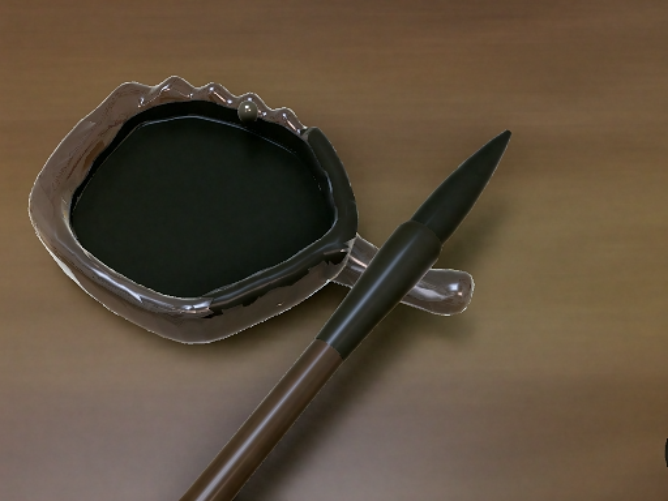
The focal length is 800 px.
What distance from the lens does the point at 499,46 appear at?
0.828 ft

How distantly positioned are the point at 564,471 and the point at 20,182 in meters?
0.157

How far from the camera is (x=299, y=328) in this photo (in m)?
0.194

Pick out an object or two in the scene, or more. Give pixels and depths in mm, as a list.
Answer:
- dish (158,167): 206 mm
- brush (392,274): 171 mm

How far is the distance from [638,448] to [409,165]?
94 millimetres

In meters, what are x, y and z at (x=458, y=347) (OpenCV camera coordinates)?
(0.030, 0.023, 0.192)

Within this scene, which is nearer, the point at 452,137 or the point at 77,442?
the point at 77,442

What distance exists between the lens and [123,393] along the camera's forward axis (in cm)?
18.3

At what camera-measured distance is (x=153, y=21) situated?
0.255m

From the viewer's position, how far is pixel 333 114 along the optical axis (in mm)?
234

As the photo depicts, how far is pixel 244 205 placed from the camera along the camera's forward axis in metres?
0.199

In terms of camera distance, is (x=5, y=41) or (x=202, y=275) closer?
(x=202, y=275)

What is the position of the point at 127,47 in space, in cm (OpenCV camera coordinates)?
(-6.4, -6.3, 24.8)

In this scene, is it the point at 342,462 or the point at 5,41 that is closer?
the point at 342,462

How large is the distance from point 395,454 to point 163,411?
0.174 feet

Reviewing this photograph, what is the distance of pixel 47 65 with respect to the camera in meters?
0.242

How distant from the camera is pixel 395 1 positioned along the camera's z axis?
0.263 meters

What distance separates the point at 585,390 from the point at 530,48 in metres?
0.117
